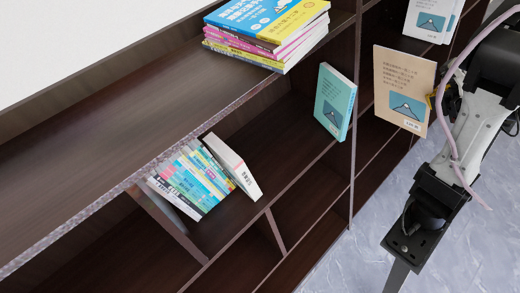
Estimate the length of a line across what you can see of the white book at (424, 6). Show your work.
Actual size ≈ 16.3 cm
Edge pixels: (409, 2), (451, 15)
Apparent size = √((451 − 409)² + (15 − 2)²) = 44 px
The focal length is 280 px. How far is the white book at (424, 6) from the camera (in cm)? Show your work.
Distance from the camera = focal length × actual size / apparent size = 280 × 16.3 / 44 = 103.7 cm
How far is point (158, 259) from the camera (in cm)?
71.7
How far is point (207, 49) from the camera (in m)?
0.67
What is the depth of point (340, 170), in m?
1.19
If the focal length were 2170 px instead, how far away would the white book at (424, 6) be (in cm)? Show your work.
Distance from the camera = focal length × actual size / apparent size = 2170 × 16.3 / 44 = 803.9 cm
